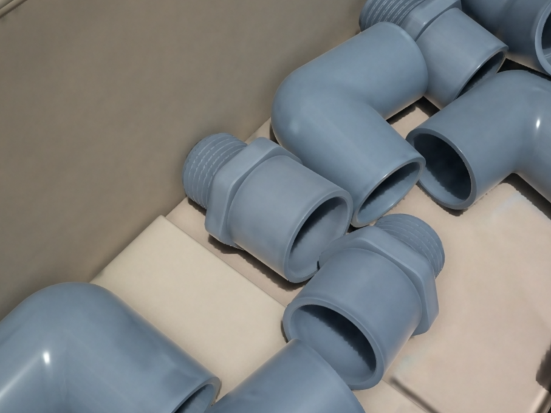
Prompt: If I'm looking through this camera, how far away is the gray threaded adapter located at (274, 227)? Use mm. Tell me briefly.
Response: Roughly 154 mm from the viewpoint.

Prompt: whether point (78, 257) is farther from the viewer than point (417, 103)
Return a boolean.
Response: False

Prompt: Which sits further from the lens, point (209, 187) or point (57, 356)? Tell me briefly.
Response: Probably point (209, 187).

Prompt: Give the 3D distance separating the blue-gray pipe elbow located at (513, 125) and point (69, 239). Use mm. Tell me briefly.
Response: 116 mm

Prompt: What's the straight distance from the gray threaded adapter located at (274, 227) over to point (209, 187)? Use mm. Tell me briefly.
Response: About 24 mm apart.

